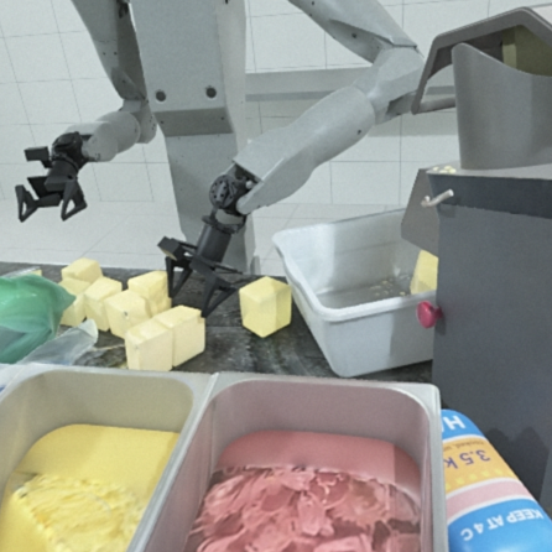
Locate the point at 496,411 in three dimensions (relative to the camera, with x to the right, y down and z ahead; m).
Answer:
(0.290, 0.179, 0.777)

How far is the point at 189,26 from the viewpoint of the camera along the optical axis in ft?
4.207

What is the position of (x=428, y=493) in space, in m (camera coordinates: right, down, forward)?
(0.144, 0.205, 0.552)

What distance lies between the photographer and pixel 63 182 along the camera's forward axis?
1200 mm

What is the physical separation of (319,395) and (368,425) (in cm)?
6.8

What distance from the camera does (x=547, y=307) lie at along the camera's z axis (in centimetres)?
63.5

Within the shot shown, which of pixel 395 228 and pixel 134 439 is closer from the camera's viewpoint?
pixel 134 439

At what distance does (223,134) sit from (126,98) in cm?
39.2

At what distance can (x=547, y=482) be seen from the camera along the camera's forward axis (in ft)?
2.336

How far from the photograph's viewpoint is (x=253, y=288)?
1.140 m

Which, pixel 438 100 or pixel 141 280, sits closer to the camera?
pixel 438 100

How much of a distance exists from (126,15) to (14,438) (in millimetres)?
1119

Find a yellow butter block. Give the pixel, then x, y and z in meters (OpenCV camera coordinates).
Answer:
[271, 297], at (-0.009, 0.042, 1.115)

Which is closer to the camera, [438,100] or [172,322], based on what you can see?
[438,100]

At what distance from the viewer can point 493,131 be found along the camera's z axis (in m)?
0.705

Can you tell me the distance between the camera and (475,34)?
743 mm

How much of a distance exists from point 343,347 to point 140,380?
360mm

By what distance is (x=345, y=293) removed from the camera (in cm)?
124.8
